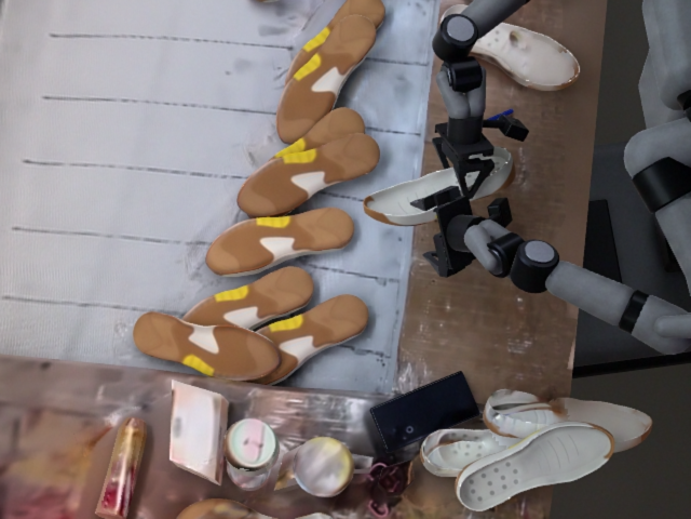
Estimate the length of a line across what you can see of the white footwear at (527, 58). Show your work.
True span ≈ 9.8 cm
Opposite edges: (515, 81), (541, 33)
Span in the image = √((541 − 515)² + (81 − 33)²) = 55 px
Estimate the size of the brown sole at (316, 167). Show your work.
True span ≈ 26.9 cm
Opposite edges: (237, 205), (374, 140)
Span in the image = √((374 − 237)² + (205 − 140)²) = 152 px
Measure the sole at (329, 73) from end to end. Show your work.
True span ≈ 26.4 cm
Opposite edges: (278, 134), (372, 22)
Span in the image = √((372 − 278)² + (134 − 22)²) = 146 px
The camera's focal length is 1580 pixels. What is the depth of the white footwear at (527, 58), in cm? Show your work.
Distance = focal length × true span ÷ span in the image = 1580 × 9.8 ÷ 55 = 281.5 cm
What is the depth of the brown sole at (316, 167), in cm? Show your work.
Distance = focal length × true span ÷ span in the image = 1580 × 26.9 ÷ 152 = 279.6 cm
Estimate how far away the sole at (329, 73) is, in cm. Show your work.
Distance = focal length × true span ÷ span in the image = 1580 × 26.4 ÷ 146 = 285.7 cm
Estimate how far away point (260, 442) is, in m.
2.46
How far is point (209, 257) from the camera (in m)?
2.79
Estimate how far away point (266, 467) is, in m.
2.46
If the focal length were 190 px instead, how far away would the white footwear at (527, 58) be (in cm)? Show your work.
Distance = focal length × true span ÷ span in the image = 190 × 9.8 ÷ 55 = 33.9 cm
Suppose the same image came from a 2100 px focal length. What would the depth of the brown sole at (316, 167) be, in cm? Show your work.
Distance = focal length × true span ÷ span in the image = 2100 × 26.9 ÷ 152 = 371.6 cm
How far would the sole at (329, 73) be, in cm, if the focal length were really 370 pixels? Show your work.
Distance = focal length × true span ÷ span in the image = 370 × 26.4 ÷ 146 = 66.9 cm
